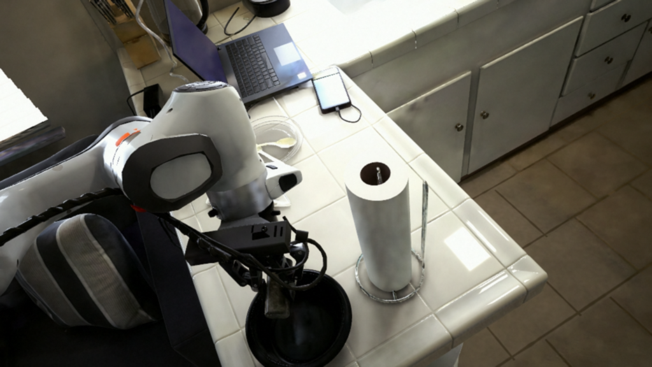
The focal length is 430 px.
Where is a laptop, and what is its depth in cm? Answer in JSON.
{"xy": [263, 72], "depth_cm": 122.9}
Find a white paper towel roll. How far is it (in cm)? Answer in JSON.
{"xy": [389, 236], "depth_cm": 63.2}
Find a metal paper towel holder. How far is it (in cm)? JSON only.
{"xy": [425, 194], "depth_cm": 63.0}
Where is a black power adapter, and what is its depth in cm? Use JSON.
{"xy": [154, 93], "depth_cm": 124.6}
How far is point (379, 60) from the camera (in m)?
1.270
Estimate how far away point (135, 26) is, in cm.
131.6
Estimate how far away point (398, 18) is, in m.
1.330
